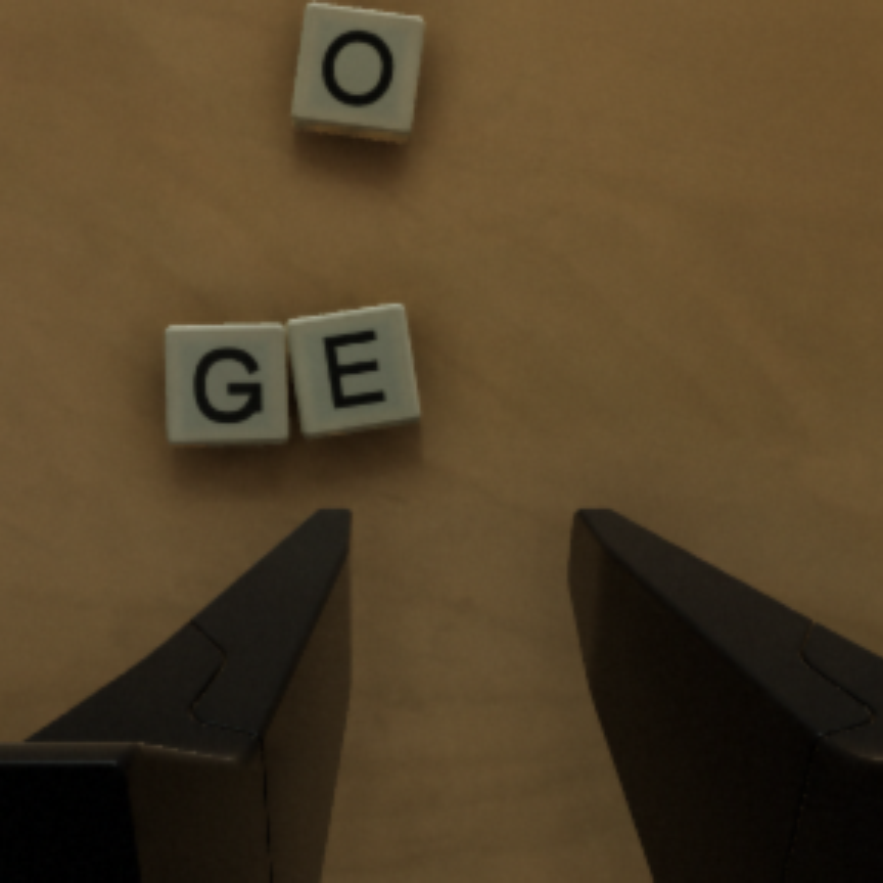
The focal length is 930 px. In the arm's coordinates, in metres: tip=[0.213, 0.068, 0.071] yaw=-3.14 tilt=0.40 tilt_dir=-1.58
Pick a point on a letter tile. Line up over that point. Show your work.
Letter tile: at (338, 93)
Spot straight below the gripper: (439, 522)
Gap right in the image ~ -0.015 m
Gap up in the image ~ 0.066 m
Image right, in the arm's axes = (cos(yaw), sin(yaw)) = (cos(-3.14), sin(-3.14)) = (-1.000, -0.002)
Image up, in the arm's axes = (-sin(yaw), cos(yaw)) = (0.002, -1.000)
Move = gap right * image right + gap up * image up = -0.015 * (-1.000, -0.002) + 0.066 * (0.002, -1.000) = (0.015, -0.066) m
Target = tip + move = (0.213, 0.068) + (0.015, -0.066) = (0.228, 0.002) m
Distance to move = sqrt(0.015**2 + (-0.066)**2) = 0.068 m
Lined up already (within 0.02 m)? 0.068 >= 0.02, so no
